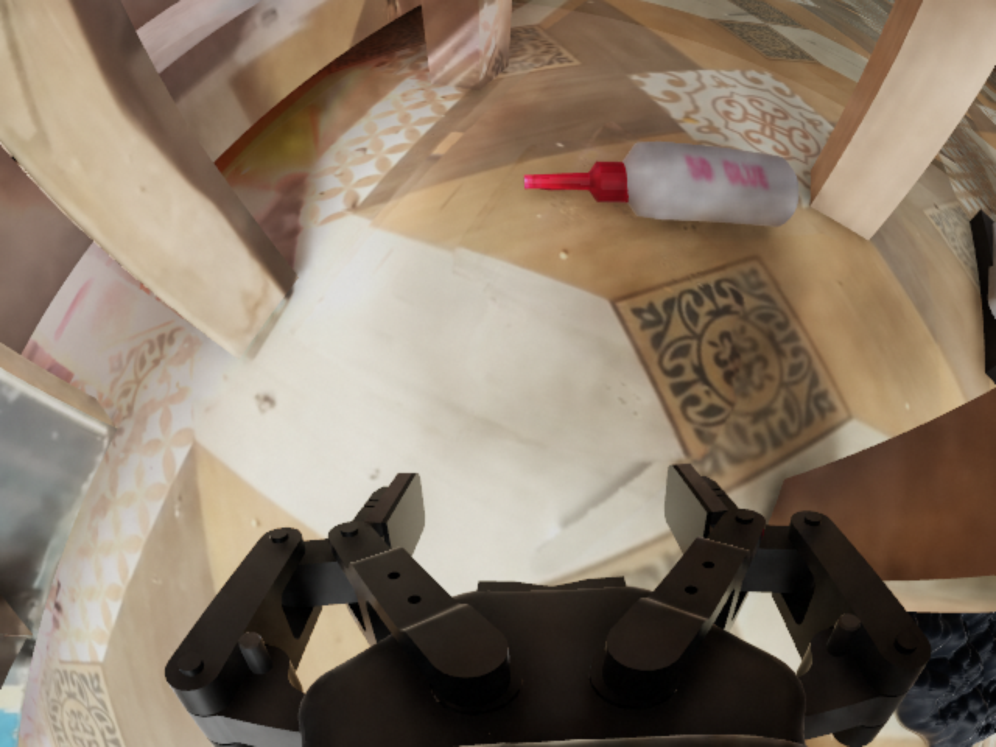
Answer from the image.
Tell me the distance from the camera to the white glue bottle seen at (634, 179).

21.2 cm

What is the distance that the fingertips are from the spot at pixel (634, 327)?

10.4 cm

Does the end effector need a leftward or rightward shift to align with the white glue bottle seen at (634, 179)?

Right

